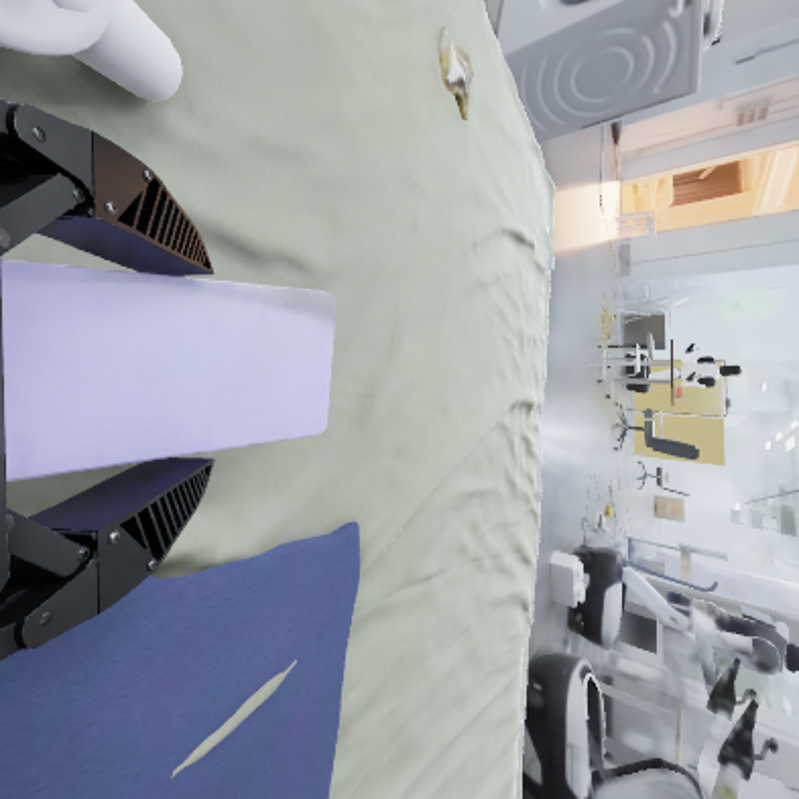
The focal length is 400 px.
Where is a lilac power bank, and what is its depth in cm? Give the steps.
Location: (141, 364)
Edges: (167, 274), (172, 457)
Size in pixels = sqrt((172 - 167)**2 + (457 - 274)**2) = 183 px
Real size ~ 7.1 cm
Depth = focal length * real size / size in pixels = 400 * 7.1 / 183 = 15.5 cm
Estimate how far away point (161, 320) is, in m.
0.153
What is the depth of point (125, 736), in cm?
20.7
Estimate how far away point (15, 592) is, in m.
0.091
